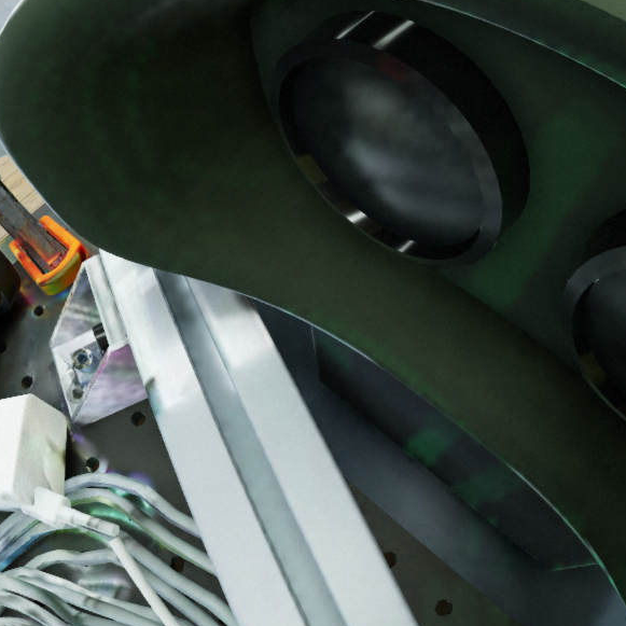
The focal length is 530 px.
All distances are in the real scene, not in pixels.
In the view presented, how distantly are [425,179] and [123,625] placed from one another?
0.151 m

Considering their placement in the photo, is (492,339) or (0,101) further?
(492,339)

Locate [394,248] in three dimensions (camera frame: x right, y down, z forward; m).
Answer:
(0.018, -0.014, 0.112)

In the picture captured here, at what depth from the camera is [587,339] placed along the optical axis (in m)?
0.090

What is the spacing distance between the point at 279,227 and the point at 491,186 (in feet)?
0.211

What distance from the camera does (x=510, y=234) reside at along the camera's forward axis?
0.317 feet

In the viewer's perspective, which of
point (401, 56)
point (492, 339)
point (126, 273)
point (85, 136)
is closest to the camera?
point (401, 56)

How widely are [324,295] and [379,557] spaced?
6.6 centimetres

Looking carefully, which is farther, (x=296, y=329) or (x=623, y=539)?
(x=296, y=329)

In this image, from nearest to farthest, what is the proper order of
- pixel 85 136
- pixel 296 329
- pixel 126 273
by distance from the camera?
pixel 85 136 → pixel 126 273 → pixel 296 329

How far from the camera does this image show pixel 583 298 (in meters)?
0.082

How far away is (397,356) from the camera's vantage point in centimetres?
12.5

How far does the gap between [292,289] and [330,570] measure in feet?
0.232

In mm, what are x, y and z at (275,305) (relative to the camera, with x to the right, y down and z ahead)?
(-10, -2, 136)

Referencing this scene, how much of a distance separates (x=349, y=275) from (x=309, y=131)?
3.9cm

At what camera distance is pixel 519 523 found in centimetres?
14.6

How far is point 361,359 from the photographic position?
149 millimetres

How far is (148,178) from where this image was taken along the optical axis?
10.9cm

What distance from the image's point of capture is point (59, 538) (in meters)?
0.163

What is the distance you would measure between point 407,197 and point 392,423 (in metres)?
0.094

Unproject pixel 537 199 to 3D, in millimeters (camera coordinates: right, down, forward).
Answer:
(39, -20, 84)

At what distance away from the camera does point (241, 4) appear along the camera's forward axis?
0.090 metres

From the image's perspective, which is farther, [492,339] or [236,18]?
[492,339]
